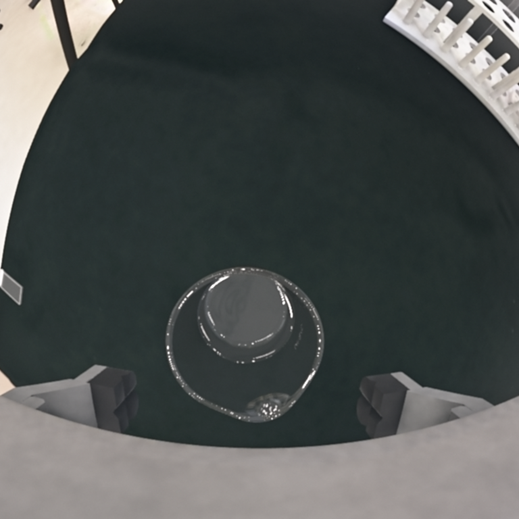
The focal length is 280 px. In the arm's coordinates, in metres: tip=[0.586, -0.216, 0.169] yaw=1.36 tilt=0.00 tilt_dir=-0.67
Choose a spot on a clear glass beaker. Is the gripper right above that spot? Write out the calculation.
Clear glass beaker: at (230, 367)
Going straight down, the gripper lands at: (248, 330)
Error right in the picture ≈ -0.011 m
Error up in the picture ≈ -0.021 m
Picture right, in the arm's axes = (cos(yaw), sin(yaw)) = (cos(1.36), sin(1.36)) = (0.209, 0.978)
Picture up, in the arm's axes = (-sin(yaw), cos(yaw)) = (-0.978, 0.209)
Move = error right * picture right + error up * picture up = -0.011 * (0.209, 0.978) + (-0.021) * (-0.978, 0.209) = (0.018, -0.015) m
New position = tip + move = (0.586, -0.216) + (0.018, -0.015) = (0.604, -0.231) m
Distance to move = sqrt(0.018^2 + (-0.015)^2) = 0.023 m
Lined up (within 0.02 m)? 0.023 >= 0.02, so no
